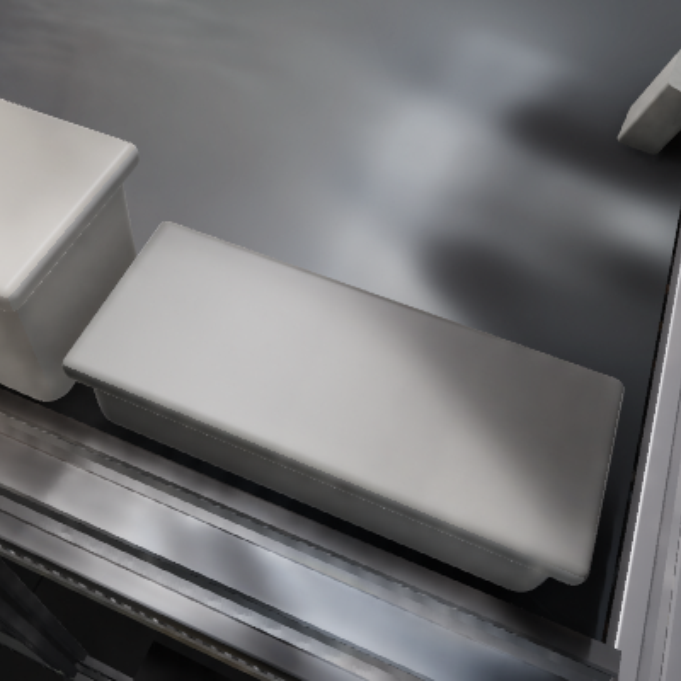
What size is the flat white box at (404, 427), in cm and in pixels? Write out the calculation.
Physical size ≈ 20.9 cm
Endpoints: (92, 318), (604, 498)
Size in pixels = √((604 - 92)² + (498 - 318)²) = 543 px
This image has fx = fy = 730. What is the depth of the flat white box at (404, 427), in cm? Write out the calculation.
Depth = focal length × physical size / size in pixels = 730 × 20.9 / 543 = 28.1 cm
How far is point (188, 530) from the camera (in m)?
0.30
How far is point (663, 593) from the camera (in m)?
0.31
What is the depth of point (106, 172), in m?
0.29
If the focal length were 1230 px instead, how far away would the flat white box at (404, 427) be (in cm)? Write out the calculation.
Depth = focal length × physical size / size in pixels = 1230 × 20.9 / 543 = 47.3 cm
